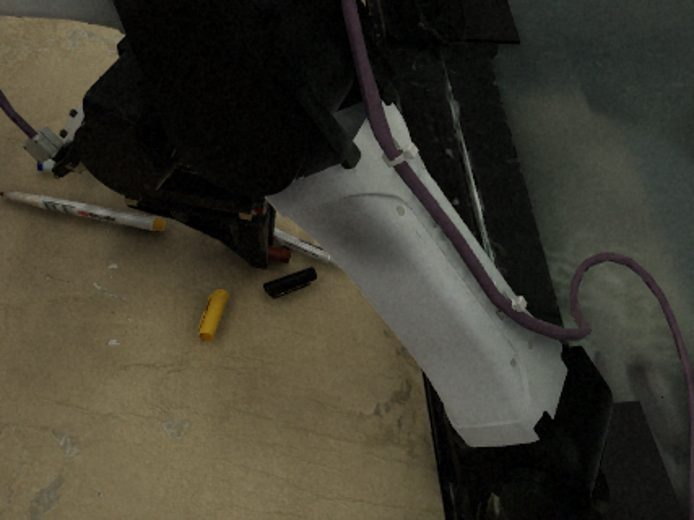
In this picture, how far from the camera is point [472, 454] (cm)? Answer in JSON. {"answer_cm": 52.9}
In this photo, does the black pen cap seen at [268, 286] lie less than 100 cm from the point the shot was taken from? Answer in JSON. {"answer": true}
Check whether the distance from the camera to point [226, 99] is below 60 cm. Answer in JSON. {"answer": true}
